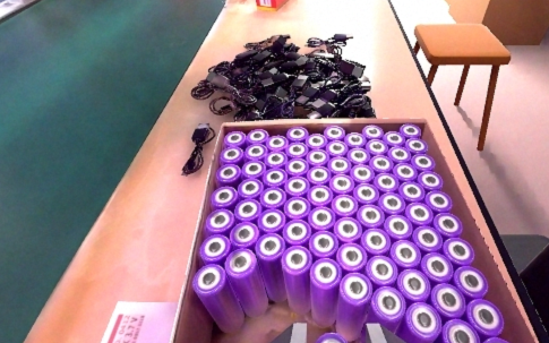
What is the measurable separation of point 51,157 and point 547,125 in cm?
185.2

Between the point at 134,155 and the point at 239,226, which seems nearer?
the point at 239,226

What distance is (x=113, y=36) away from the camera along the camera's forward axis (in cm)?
59.6

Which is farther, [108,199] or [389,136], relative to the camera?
[108,199]

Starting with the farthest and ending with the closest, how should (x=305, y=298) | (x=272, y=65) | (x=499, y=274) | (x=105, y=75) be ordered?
(x=105, y=75)
(x=272, y=65)
(x=305, y=298)
(x=499, y=274)

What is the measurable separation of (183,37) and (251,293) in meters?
0.504

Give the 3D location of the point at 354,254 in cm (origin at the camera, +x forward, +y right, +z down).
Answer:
(18.4, 4.9, 4.8)

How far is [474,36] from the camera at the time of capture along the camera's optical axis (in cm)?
110.7

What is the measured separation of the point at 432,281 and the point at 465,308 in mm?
20

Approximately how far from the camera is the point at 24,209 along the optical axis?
0.337m

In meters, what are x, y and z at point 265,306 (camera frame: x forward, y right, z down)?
(0.230, -0.003, 0.093)

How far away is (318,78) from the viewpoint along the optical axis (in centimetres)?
39.0

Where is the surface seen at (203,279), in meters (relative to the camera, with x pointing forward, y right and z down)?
(0.187, -0.037, 0.059)

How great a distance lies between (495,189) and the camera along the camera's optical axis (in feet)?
3.754

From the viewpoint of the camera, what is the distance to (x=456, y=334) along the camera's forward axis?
0.489 ft

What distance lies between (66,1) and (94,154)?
1.823ft

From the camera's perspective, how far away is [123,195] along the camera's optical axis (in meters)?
0.326

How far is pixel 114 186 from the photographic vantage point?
0.346 m

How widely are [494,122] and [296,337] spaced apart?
1685 millimetres

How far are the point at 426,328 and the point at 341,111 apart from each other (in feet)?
0.771

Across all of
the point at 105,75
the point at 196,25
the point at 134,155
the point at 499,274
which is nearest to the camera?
the point at 499,274

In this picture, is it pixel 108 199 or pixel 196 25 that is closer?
pixel 108 199

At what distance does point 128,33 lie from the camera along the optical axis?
0.602 meters
